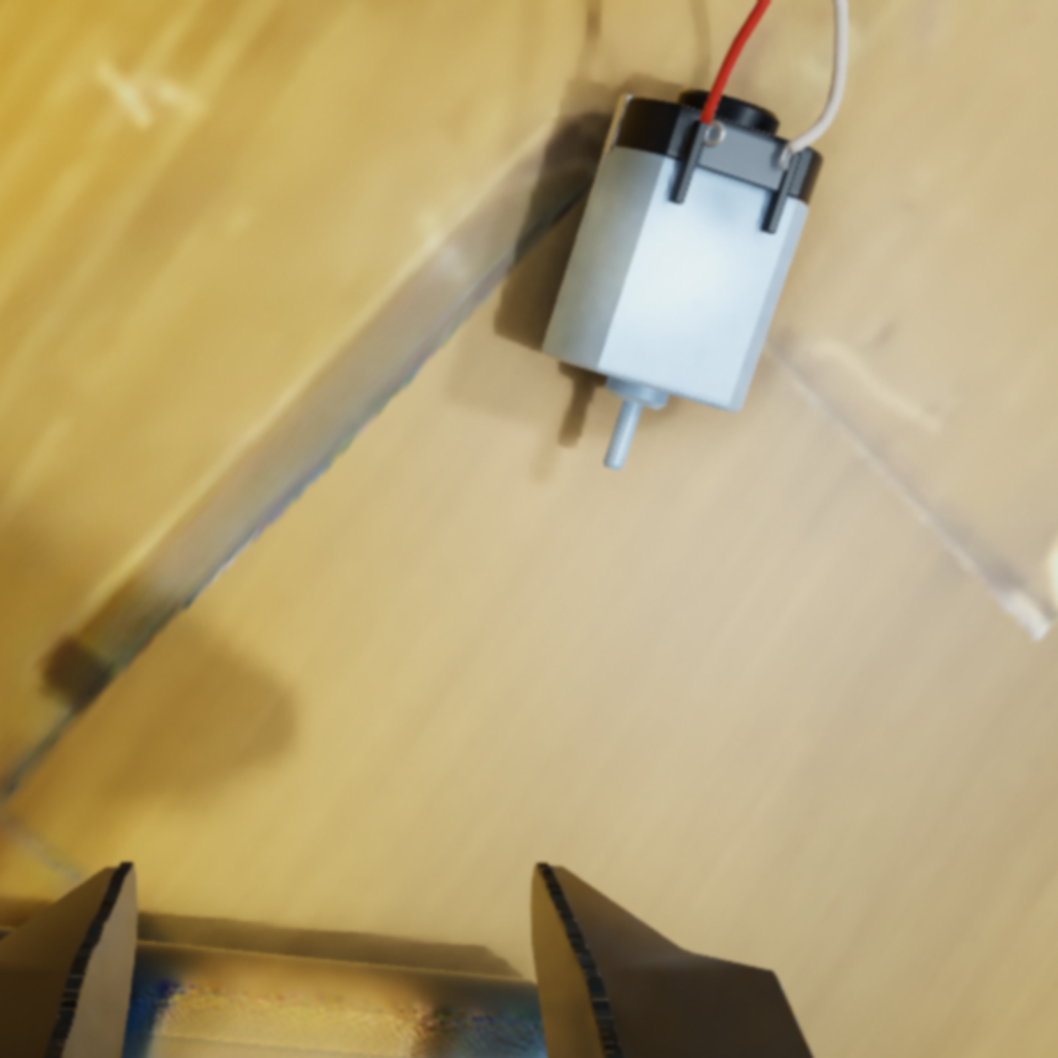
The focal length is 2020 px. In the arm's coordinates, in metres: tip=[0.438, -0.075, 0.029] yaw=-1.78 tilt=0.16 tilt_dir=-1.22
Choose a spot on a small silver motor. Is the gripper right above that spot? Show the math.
Small silver motor: at (703, 304)
Spot straight below the gripper: (284, 769)
Error right in the picture ≈ 0.038 m
Error up in the picture ≈ 0.048 m
Picture right, in the arm's axes = (cos(yaw), sin(yaw)) = (cos(-1.78), sin(-1.78)) = (-0.208, -0.978)
Picture up, in the arm's axes = (-sin(yaw), cos(yaw)) = (0.978, -0.208)
Move = error right × picture right + error up × picture up = 0.038 × (-0.208, -0.978) + 0.048 × (0.978, -0.208) = (0.039, -0.047) m
New position = tip + move = (0.438, -0.075) + (0.039, -0.047) = (0.477, -0.122) m
Distance to move = √(0.039² + (-0.047)²) = 0.061 m
Lined up (within 0.02 m)? 0.061 ≥ 0.02, so no
